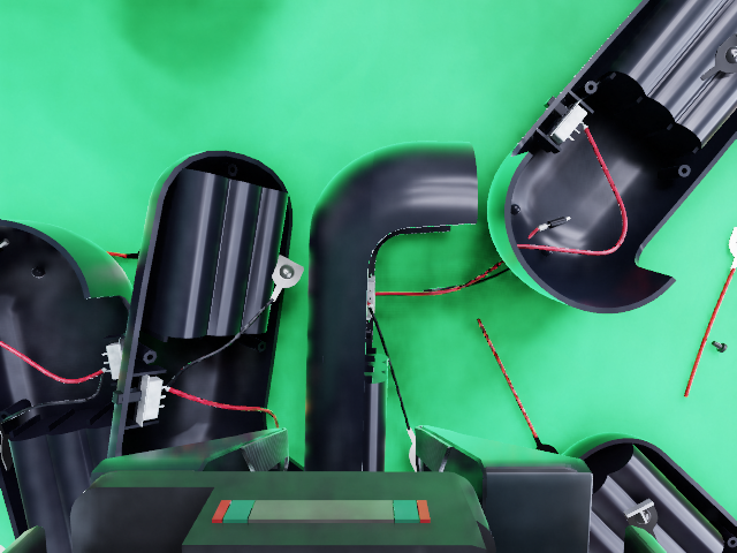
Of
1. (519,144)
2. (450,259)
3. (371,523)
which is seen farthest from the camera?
(450,259)

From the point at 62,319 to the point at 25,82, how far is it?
9.3 centimetres

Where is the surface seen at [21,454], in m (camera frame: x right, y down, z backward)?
(-0.123, 0.063, -0.167)

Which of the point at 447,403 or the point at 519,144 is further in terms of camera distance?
the point at 447,403

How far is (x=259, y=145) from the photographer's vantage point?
18.5 cm

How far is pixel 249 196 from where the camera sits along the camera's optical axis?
15.7 centimetres

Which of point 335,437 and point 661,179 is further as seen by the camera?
point 661,179

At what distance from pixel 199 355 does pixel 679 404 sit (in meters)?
0.199

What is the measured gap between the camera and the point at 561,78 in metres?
0.184

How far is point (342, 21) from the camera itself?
0.181m

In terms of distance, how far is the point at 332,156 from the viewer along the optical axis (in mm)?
186

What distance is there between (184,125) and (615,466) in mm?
208

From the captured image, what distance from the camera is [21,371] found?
0.183 metres

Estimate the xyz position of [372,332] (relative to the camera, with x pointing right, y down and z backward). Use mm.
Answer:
(2, 22, -189)

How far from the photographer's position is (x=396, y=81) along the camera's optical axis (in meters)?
0.183

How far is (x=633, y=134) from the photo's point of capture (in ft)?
0.603

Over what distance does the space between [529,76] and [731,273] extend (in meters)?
0.114
